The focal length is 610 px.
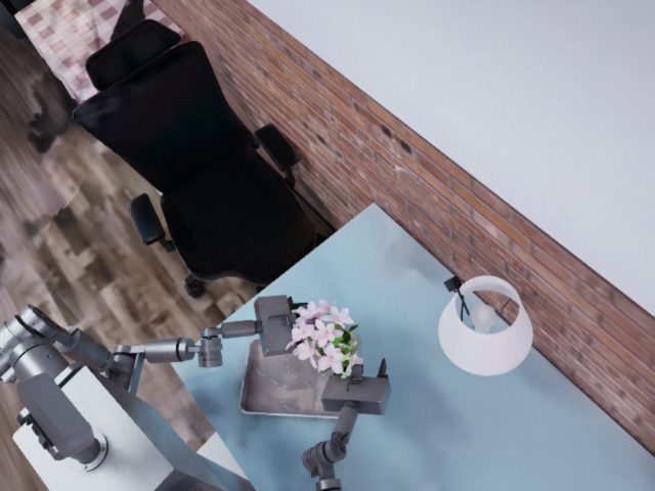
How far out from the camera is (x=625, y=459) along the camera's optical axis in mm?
1454

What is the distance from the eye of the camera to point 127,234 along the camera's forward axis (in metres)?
3.026

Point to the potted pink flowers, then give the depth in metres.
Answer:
[337,351], 1.483 metres

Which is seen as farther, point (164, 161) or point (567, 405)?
point (164, 161)

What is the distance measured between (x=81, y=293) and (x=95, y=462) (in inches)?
79.71

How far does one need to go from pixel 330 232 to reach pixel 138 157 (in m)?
0.920

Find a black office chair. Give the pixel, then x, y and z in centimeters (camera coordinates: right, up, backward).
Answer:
(180, 151), at (-58.1, 37.1, -241.0)

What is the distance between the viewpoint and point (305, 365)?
172.0cm

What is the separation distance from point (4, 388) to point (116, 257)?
75.6 cm

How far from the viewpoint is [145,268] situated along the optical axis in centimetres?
290.5

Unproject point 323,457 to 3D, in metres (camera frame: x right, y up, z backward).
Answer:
(-0.008, -0.466, -1.336)

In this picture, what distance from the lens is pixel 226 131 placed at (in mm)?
2482

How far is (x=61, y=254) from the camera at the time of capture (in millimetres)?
3044

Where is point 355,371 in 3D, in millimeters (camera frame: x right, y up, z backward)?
(69, -311, -1498)

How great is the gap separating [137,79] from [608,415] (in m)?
1.804

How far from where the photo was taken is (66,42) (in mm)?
2688

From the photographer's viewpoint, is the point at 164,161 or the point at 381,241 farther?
the point at 164,161

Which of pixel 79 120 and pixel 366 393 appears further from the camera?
pixel 79 120

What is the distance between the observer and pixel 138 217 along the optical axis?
2.262m
